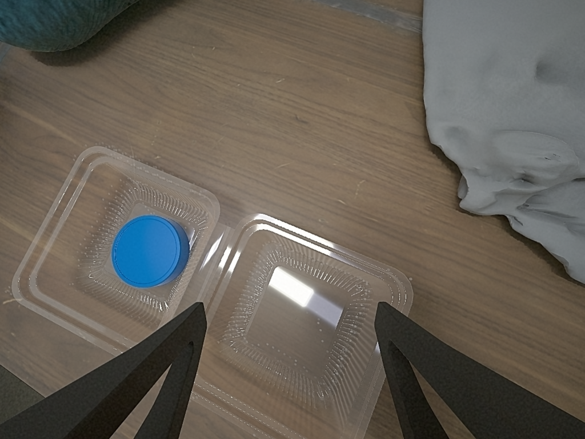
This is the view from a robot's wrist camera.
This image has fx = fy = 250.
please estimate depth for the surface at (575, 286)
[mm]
195 millimetres.
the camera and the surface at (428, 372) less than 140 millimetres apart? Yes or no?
Yes.
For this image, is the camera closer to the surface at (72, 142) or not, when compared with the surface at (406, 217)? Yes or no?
No.
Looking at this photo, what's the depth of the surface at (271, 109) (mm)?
245 millimetres.
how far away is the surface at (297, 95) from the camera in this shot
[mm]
244 millimetres.
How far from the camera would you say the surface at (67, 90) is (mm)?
273 millimetres.
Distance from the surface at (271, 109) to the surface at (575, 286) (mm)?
296 millimetres.
